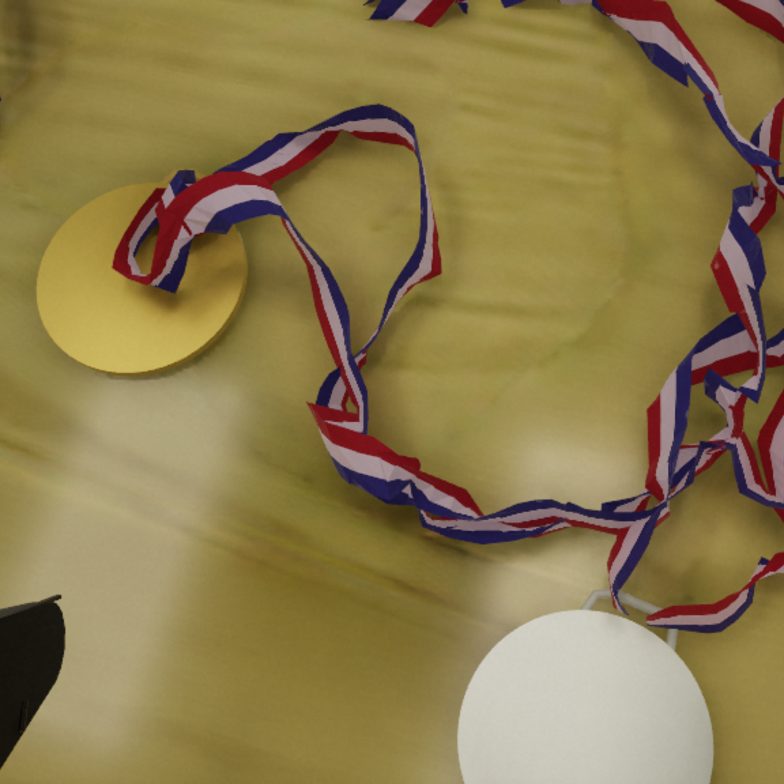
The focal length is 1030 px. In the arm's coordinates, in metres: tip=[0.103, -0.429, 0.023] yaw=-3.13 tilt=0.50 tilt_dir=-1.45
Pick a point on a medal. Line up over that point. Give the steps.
Medal: pixel (174, 203)
Going straight down, the gripper lands at: (466, 668)
Error right in the picture ≈ -0.048 m
Error up in the picture ≈ 0.074 m
Picture right, in the arm's axes = (cos(yaw), sin(yaw)) = (cos(-3.13), sin(-3.13)) = (-1.000, -0.012)
Picture up, in the arm's axes = (-sin(yaw), cos(yaw)) = (0.012, -1.000)
Move = error right × picture right + error up × picture up = -0.048 × (-1.000, -0.012) + 0.074 × (0.012, -1.000) = (0.049, -0.073) m
Target = tip + move = (0.103, -0.429) + (0.049, -0.073) = (0.152, -0.502) m
Length of the move = √(0.049² + (-0.073)²) = 0.088 m
Already lined up (within 0.02 m)? 0.088 ≥ 0.02, so no
